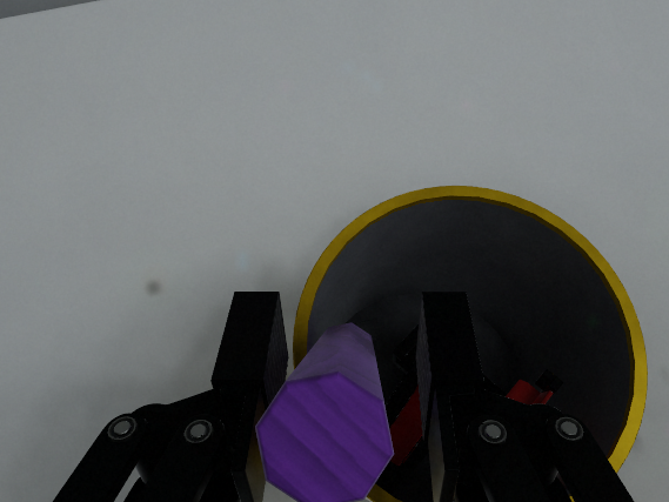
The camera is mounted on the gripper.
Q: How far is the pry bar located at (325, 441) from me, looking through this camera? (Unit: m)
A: Its depth is about 0.057 m.
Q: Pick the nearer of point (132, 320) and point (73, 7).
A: The nearer one is point (132, 320).
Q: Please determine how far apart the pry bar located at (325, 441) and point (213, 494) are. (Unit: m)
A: Roughly 0.036 m in a straight line.
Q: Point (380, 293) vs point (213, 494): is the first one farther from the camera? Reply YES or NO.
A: YES
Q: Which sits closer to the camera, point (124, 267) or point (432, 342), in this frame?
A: Point (432, 342) is closer.
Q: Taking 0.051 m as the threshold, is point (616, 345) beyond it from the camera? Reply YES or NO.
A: YES
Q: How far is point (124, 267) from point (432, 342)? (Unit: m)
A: About 0.153 m apart.
